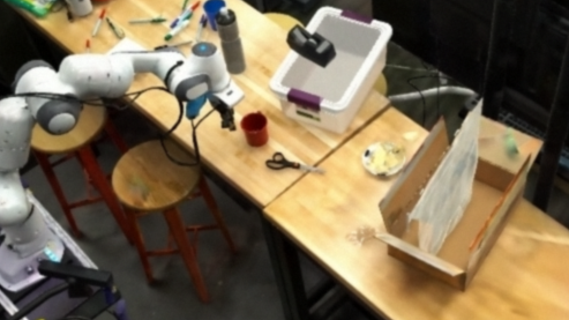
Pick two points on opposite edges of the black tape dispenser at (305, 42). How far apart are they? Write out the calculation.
Physical span ≈ 16.8 cm
Edges: (288, 33), (334, 58)
Apparent span = sqrt((334 - 288)^2 + (58 - 33)^2) = 52 px
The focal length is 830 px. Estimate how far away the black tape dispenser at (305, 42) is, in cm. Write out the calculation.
Depth = focal length * physical span / apparent span = 830 * 16.8 / 52 = 268.2 cm
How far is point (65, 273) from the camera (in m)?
1.95
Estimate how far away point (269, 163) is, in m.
2.69
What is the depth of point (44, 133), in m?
3.21
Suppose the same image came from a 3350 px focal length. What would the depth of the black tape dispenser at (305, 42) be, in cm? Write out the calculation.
Depth = focal length * physical span / apparent span = 3350 * 16.8 / 52 = 1082.3 cm
